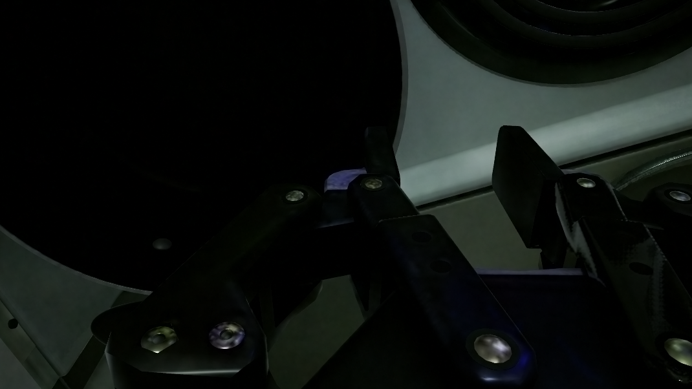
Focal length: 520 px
The forward distance from the fingertips along the approach axis to the point at x=320, y=66 is 0.159 metres.
For alignment with the point at x=320, y=66, the direction of travel is left.
